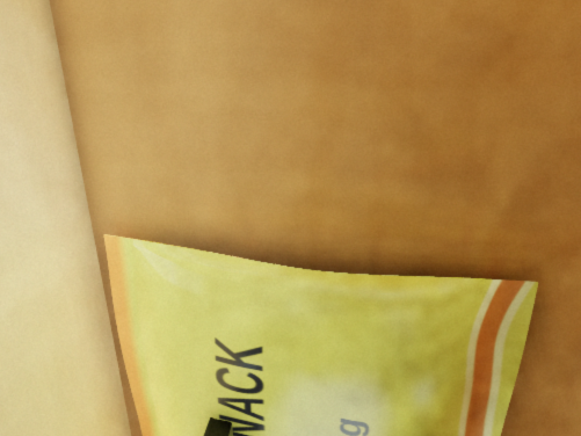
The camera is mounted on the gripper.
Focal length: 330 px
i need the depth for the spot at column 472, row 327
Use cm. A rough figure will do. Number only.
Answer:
8
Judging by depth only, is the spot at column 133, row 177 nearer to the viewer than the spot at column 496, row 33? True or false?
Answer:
False
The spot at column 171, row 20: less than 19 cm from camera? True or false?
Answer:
True
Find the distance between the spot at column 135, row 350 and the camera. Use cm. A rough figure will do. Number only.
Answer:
12
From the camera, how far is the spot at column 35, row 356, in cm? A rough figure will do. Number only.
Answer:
11
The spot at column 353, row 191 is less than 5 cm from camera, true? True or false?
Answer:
False
